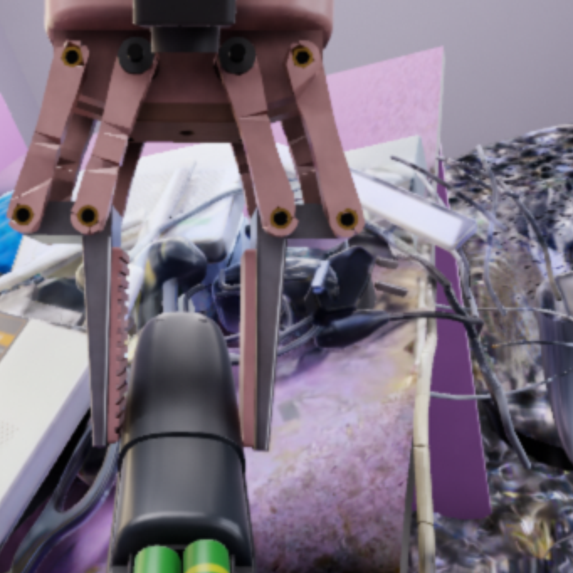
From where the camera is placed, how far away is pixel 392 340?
1.346 feet

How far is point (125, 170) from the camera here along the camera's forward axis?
19.6 cm

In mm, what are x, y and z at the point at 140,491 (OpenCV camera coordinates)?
(-36, 50, 148)

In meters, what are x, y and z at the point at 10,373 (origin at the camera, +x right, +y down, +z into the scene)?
(-0.164, 0.052, 0.345)

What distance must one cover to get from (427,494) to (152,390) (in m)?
0.182

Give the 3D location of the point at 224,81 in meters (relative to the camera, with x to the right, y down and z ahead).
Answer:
(-0.019, -0.057, 0.175)

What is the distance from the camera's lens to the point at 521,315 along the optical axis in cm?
169.0

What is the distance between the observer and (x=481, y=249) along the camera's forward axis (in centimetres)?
190.8

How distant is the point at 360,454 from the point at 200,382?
169 millimetres

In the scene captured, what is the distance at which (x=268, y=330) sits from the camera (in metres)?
0.178

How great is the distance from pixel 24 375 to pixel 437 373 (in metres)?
1.011

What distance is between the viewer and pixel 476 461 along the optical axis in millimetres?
1358

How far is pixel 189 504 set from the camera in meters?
0.144

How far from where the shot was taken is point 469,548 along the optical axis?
54.76 inches

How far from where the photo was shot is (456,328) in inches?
46.54
